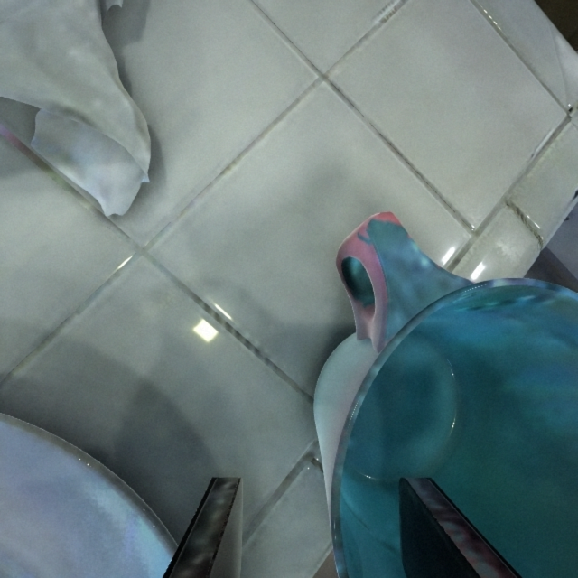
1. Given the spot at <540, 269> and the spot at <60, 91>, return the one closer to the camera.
The spot at <60, 91>
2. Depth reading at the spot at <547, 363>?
0.098m
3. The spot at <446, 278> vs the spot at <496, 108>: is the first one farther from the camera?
No
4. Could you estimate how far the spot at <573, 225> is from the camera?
1.049m
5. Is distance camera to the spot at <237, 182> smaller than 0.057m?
No
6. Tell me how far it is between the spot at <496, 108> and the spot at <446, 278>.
0.143m
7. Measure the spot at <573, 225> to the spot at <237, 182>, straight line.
1.396m
